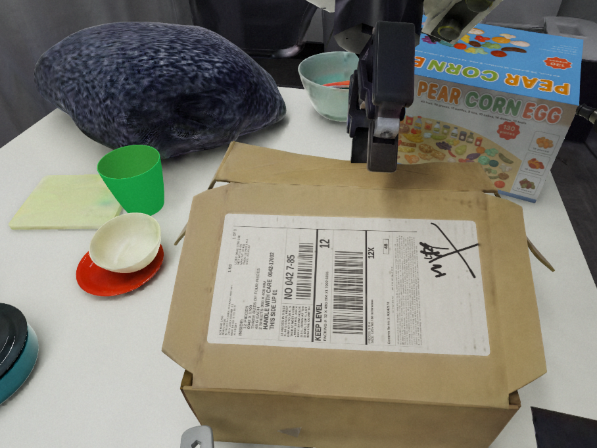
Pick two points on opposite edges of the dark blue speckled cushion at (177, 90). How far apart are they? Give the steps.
True size: about 39.4 cm
Opposite edges: (37, 90), (278, 90)
Apparent size = 278 - 37 = 241 px
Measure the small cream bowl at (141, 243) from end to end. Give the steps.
True size: about 8.5 cm
Opposite edges: (90, 242), (160, 242)
Apparent size = 160 - 90 = 70 px
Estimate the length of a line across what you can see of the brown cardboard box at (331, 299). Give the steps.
True size: about 27.2 cm
Opposite edges: (174, 286), (539, 318)
Apparent size = sqrt((539 - 174)^2 + (318 - 286)^2) = 366 px
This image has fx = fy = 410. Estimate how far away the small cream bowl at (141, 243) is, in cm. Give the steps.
Depth = focal length * true size / apparent size = 410 * 8.5 / 70 = 49.8 cm
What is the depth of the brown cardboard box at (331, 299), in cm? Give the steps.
Depth = focal length * true size / apparent size = 410 * 27.2 / 366 = 30.5 cm
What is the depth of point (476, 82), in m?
0.56
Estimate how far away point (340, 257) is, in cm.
32.1
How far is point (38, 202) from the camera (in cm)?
58.3
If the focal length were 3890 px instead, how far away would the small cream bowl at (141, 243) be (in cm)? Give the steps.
Depth = focal length * true size / apparent size = 3890 * 8.5 / 70 = 472.4 cm
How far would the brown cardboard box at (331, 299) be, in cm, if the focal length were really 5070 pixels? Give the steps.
Depth = focal length * true size / apparent size = 5070 * 27.2 / 366 = 376.8 cm
